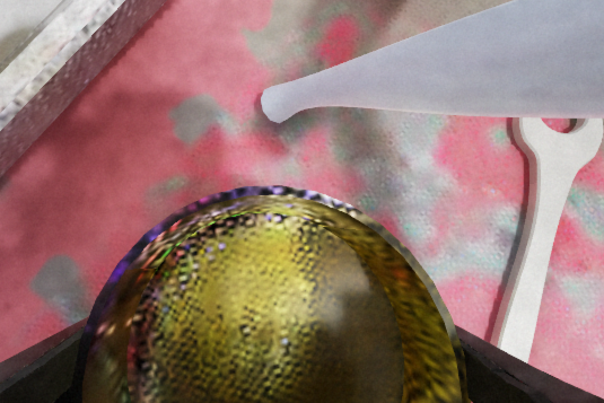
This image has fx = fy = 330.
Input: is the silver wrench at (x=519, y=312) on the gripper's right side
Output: Yep
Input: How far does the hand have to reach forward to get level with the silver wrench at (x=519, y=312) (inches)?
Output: 1.0 inches
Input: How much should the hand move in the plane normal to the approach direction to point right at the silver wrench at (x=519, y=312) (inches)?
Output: Right 3.8 inches / down 0.8 inches
